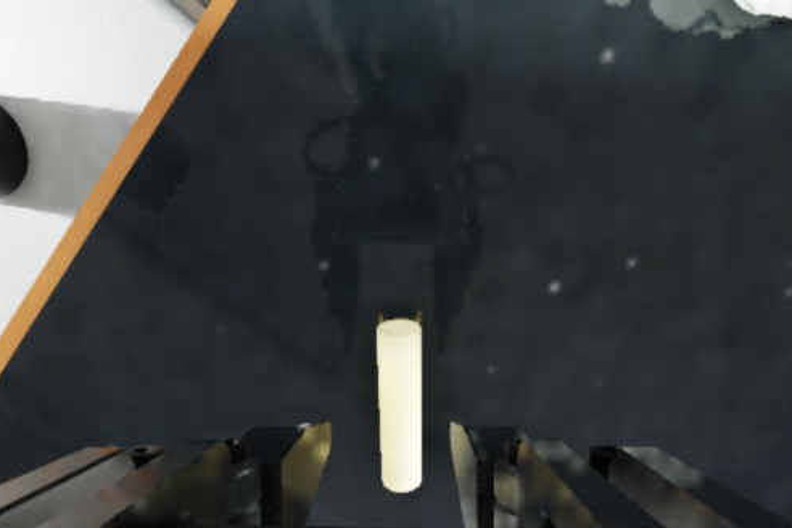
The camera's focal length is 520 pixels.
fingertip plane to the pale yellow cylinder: 0.8cm
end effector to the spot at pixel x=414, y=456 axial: 2.2cm
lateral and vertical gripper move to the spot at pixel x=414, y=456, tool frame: 0.7cm right / 1.3cm down
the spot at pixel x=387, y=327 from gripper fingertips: 3.3cm
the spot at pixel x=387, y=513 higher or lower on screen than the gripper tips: lower
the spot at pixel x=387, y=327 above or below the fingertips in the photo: above
